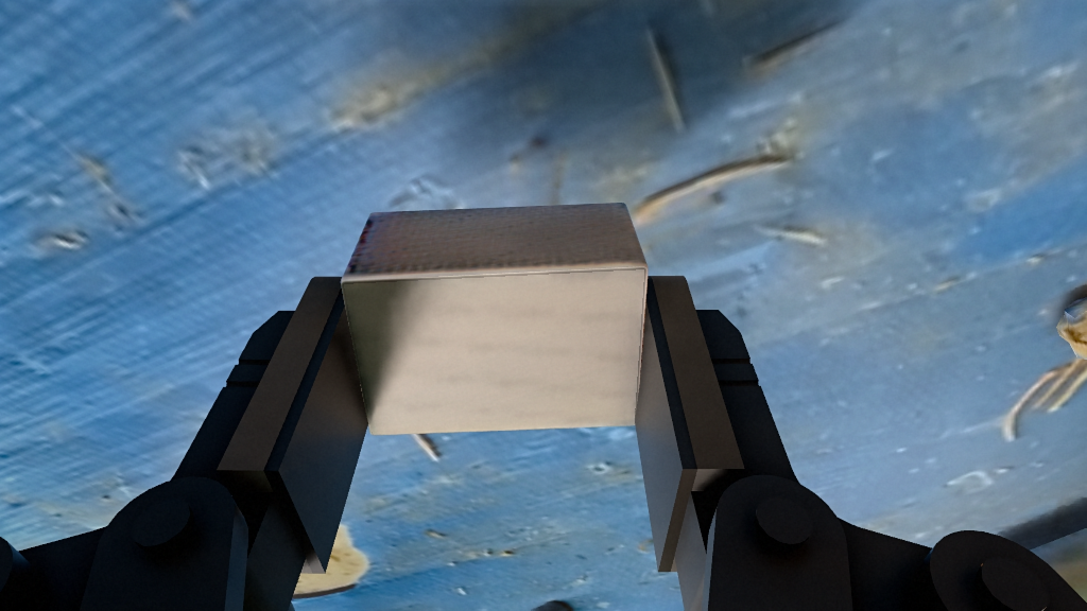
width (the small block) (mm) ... 41
